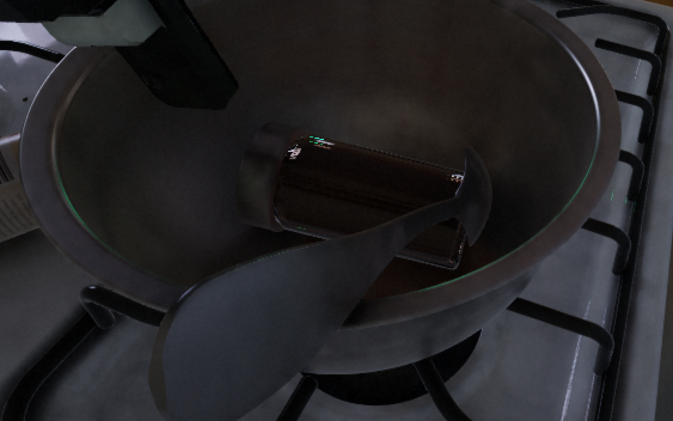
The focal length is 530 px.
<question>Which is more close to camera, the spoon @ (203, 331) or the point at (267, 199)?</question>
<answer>the spoon @ (203, 331)</answer>
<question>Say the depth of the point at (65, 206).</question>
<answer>approximately 15.4 centimeters</answer>
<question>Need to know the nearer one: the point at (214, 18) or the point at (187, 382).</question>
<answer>the point at (187, 382)</answer>
